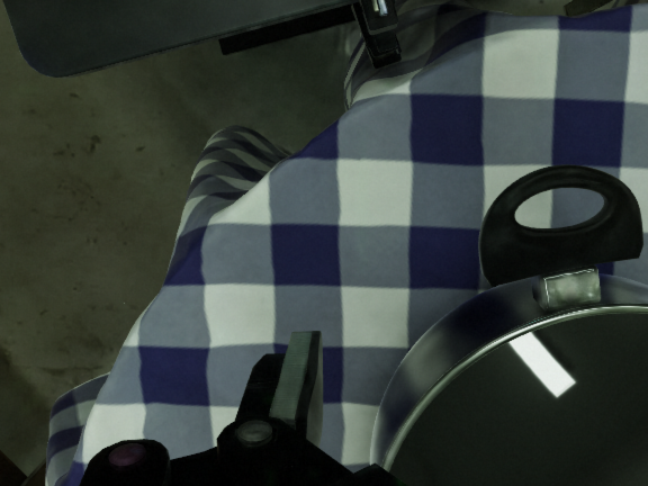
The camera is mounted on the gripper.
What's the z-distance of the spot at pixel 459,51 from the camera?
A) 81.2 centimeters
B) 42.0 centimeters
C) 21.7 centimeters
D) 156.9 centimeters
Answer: B)
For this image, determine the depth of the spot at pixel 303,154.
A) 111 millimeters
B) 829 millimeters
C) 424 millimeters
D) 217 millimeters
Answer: C)
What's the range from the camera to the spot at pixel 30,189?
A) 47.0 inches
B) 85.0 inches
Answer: A)
